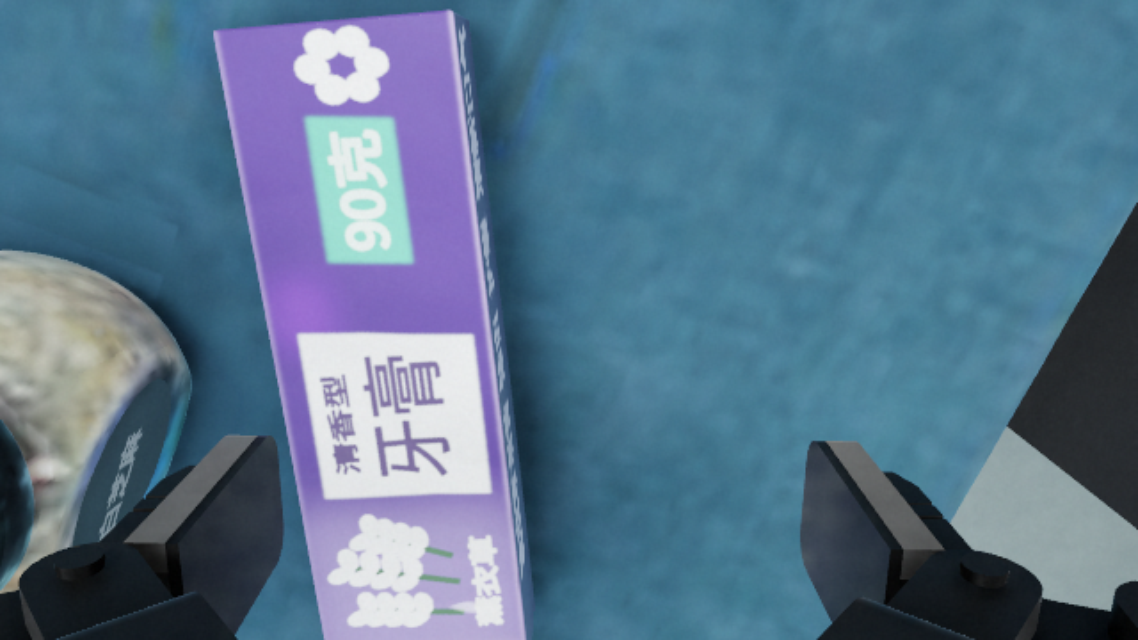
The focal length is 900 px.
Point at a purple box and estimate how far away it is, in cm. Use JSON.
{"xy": [322, 221], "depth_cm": 22.8}
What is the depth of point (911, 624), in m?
0.083
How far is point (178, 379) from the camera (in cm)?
26.0
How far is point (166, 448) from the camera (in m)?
0.272
